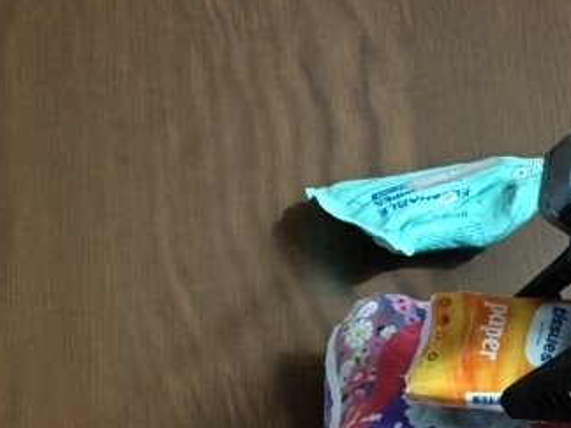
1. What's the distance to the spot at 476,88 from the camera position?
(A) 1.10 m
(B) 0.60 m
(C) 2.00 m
C
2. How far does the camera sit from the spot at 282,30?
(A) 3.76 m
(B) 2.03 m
B
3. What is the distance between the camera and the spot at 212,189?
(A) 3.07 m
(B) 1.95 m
B
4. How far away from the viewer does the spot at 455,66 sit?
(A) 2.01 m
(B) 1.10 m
A
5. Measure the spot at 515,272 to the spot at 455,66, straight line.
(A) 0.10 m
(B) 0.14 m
B
